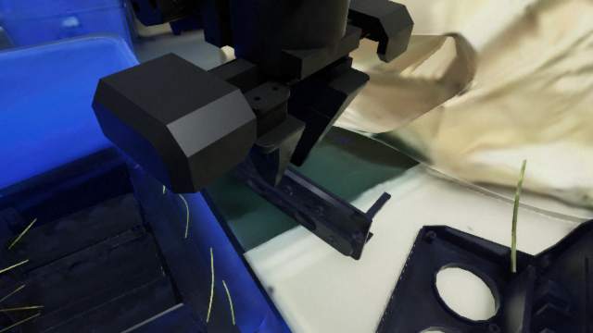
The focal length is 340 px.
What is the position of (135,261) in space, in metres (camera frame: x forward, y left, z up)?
(0.477, 0.224, -0.132)

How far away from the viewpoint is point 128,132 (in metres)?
0.127

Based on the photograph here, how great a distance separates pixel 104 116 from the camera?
0.447 feet

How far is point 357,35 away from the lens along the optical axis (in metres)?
0.173

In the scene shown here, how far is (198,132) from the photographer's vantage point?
0.398ft

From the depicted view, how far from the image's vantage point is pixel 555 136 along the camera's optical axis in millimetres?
261

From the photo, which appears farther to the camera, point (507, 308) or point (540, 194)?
point (540, 194)

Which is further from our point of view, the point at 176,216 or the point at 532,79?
the point at 176,216

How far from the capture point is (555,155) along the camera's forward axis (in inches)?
10.56

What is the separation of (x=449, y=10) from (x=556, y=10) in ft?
0.208

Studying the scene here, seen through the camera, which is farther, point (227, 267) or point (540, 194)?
point (227, 267)

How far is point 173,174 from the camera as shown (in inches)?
4.81

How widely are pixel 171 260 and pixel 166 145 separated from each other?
54.3 centimetres

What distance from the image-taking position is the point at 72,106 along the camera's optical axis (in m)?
0.591

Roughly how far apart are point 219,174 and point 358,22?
0.134 m

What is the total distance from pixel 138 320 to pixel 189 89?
42.4 cm

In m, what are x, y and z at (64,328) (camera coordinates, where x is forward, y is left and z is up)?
(0.384, 0.260, -0.182)
